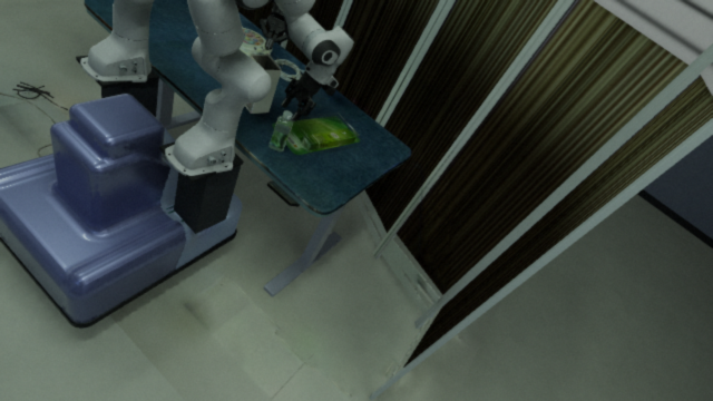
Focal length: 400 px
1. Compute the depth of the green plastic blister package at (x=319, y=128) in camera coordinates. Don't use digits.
five feet
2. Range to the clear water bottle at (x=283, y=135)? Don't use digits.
five feet
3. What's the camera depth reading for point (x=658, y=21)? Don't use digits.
four feet
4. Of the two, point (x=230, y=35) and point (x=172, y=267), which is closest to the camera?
point (x=230, y=35)
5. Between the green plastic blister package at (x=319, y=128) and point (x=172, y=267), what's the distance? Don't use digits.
three feet
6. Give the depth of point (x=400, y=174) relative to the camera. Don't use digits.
seven feet
